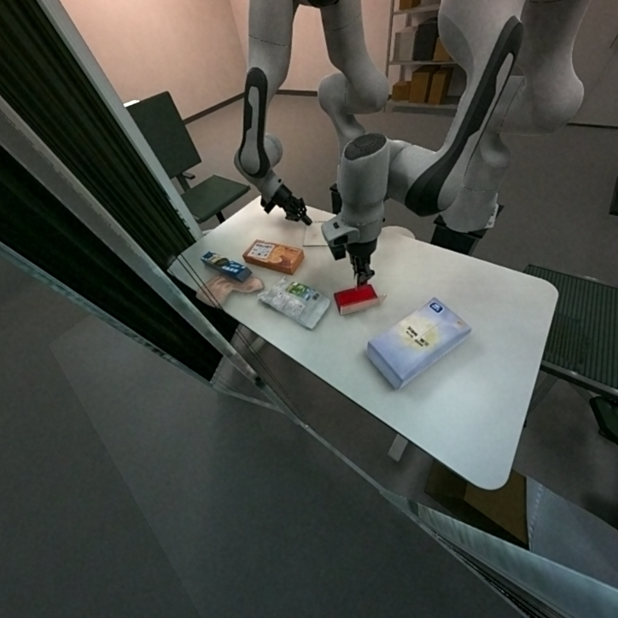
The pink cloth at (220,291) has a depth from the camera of eight hundred six millimetres.
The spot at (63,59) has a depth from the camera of five hundred ninety-two millimetres.
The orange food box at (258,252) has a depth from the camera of eight hundred seventy millimetres.
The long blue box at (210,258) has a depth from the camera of eight hundred ninety-four millimetres.
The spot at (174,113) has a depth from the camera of one thousand six hundred seventy-eight millimetres.
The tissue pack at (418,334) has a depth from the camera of five hundred forty-six millimetres.
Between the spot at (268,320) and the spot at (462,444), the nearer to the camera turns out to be the spot at (462,444).
